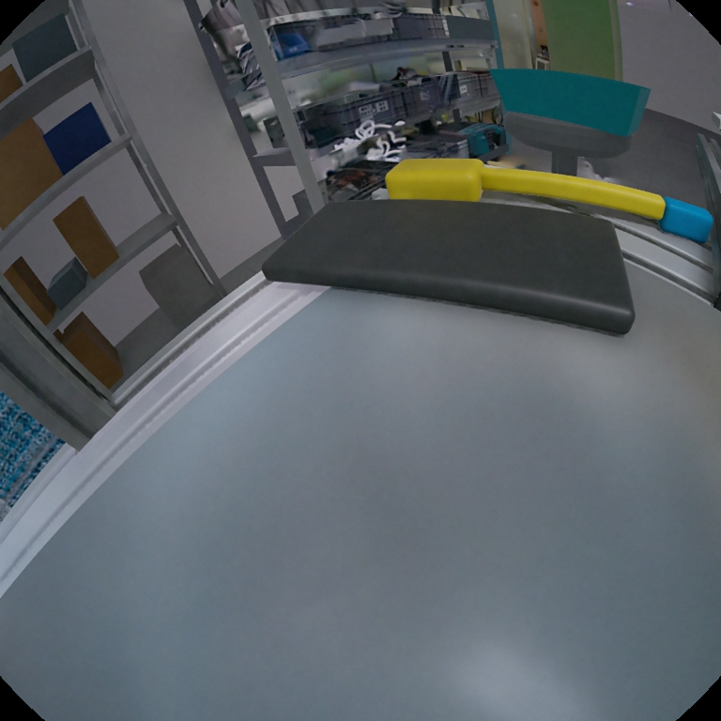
range to the yellow brush @ (405, 186) = 18.2 centimeters
deeper of the point at (251, 445) and the dark grey rectangular slab @ (422, 251) = the dark grey rectangular slab @ (422, 251)
depth reading for the point at (294, 516) = 8.2 centimeters
the point at (146, 529) camera distance = 8.7 centimeters
the point at (326, 222) camera depth = 16.7 centimeters
the point at (276, 549) depth from viewpoint = 7.7 centimeters
